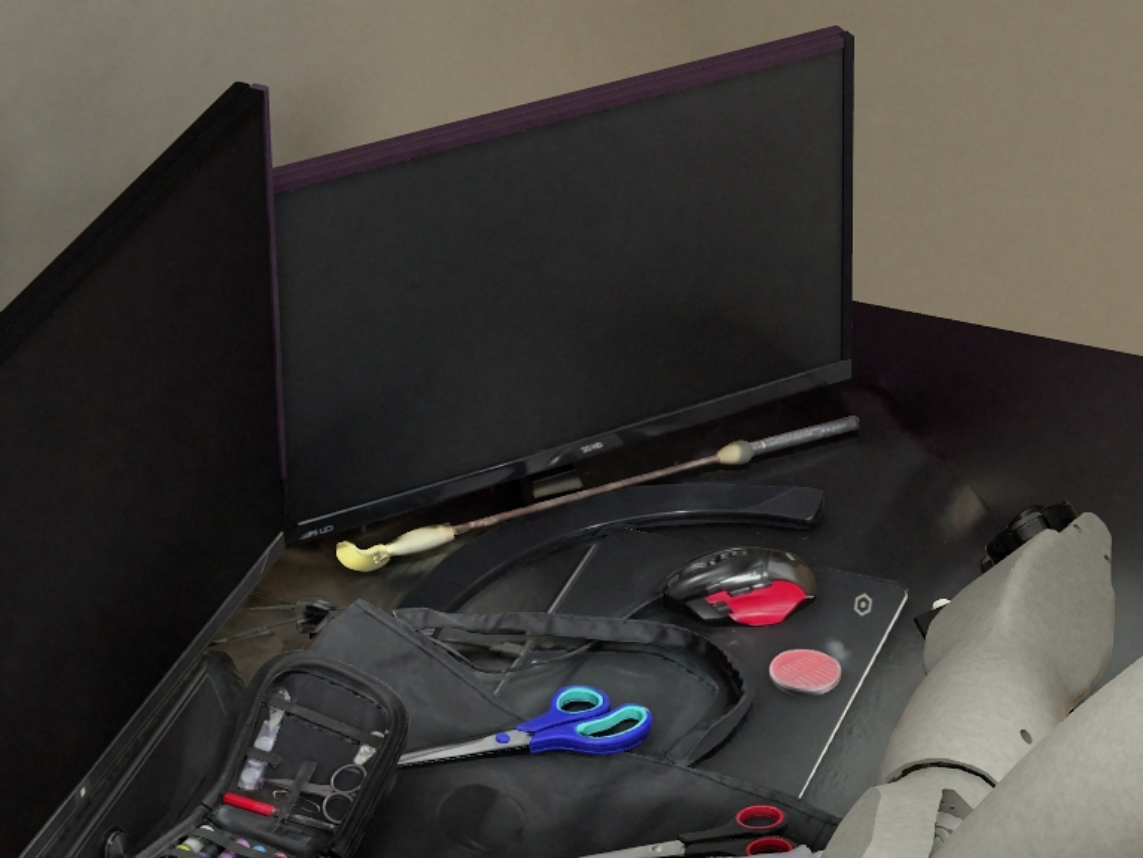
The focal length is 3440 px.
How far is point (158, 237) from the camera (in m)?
2.275
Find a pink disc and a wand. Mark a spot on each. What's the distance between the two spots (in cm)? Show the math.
Pink disc: pixel (796, 668), depth: about 261.9 cm
Wand: pixel (737, 450), depth: about 284.4 cm
Offset across the image: about 17.1 cm
Depth offset = 284.4 - 261.9 = 22.5 cm
Distance = sqrt(offset across the image^2 + depth offset^2) = sqrt(17.1^2 + 22.5^2) = 28.3 cm
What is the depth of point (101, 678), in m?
2.341
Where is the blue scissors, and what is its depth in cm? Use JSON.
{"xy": [558, 723], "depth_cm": 253.8}
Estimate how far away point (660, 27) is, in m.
3.961
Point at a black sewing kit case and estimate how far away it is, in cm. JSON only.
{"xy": [322, 688], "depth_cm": 243.2}
